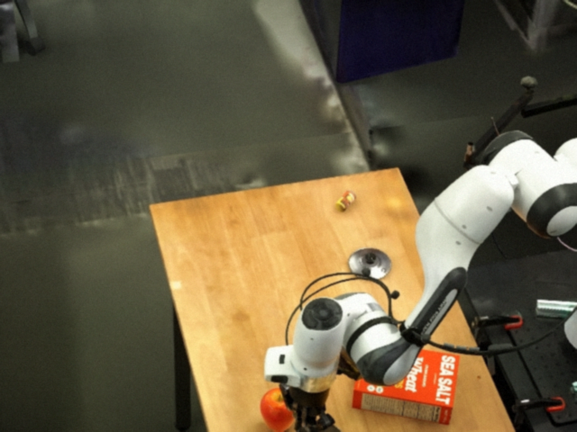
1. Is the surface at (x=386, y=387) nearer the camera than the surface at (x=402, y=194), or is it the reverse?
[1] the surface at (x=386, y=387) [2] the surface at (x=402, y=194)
[1] the surface at (x=386, y=387)
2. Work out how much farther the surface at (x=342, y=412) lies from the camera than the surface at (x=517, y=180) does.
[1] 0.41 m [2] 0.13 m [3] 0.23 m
[1] 0.41 m
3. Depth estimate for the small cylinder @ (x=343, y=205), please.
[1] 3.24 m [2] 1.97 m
[1] 3.24 m
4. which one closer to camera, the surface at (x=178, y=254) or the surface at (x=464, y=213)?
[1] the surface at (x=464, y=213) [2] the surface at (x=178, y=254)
[1] the surface at (x=464, y=213)
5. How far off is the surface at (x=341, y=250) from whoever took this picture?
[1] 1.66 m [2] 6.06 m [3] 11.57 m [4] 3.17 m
[4] 3.17 m
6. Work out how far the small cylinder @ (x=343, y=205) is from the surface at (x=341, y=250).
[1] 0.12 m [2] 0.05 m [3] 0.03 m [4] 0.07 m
[1] 0.12 m
